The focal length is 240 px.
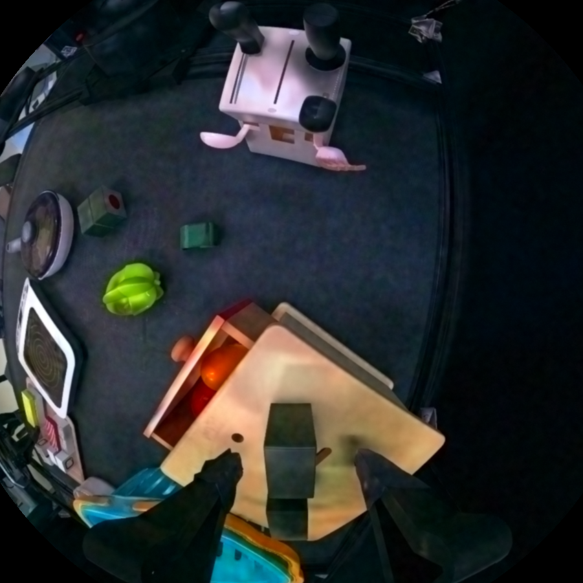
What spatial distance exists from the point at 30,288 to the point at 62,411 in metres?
0.182

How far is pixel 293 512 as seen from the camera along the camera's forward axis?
8.6 centimetres

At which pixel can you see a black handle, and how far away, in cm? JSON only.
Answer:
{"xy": [228, 24], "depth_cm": 5.6}

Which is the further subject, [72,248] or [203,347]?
[72,248]

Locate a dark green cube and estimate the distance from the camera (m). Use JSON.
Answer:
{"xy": [85, 220], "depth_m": 0.188}

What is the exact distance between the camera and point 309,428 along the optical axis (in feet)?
0.311

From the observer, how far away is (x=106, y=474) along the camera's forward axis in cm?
25.6

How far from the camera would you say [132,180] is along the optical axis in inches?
8.73

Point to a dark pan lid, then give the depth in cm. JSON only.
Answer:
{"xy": [36, 254], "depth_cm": 18.5}

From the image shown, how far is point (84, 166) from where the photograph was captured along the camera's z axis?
8.64 inches

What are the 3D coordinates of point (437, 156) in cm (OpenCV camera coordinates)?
(17.0, -15.8, 21.7)

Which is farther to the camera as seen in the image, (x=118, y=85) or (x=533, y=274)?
(x=118, y=85)

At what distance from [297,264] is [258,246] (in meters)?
0.041

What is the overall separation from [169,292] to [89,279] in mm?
127

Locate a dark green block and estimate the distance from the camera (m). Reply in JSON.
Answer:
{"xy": [105, 204], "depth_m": 0.188}

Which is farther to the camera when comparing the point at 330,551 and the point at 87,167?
the point at 330,551

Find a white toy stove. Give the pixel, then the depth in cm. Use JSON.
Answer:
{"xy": [59, 363], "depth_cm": 20.5}

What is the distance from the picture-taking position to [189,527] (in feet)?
0.144

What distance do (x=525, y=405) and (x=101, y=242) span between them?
43.5 centimetres

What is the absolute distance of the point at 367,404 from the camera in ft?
0.396

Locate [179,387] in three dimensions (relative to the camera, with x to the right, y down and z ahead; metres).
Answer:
(-0.068, 0.058, 0.130)

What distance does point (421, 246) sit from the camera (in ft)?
0.740
